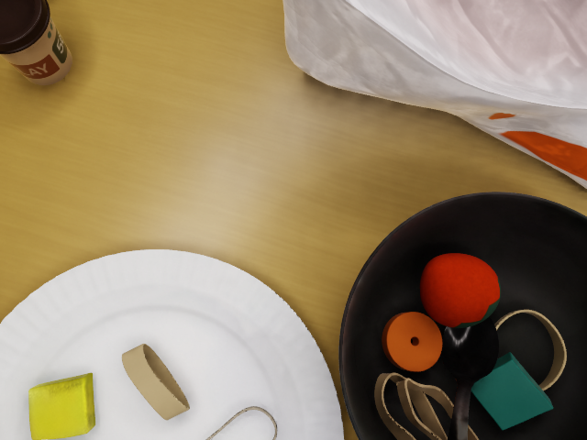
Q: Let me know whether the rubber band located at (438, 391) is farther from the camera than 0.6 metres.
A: no
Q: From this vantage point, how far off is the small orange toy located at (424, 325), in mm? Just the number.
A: 285
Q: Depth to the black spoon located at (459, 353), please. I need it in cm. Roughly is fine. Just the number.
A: 28
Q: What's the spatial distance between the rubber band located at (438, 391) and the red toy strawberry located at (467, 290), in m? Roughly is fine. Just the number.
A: 0.07
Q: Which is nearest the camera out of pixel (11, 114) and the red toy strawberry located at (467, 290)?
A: red toy strawberry located at (467, 290)
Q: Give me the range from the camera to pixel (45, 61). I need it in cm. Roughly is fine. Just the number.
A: 32
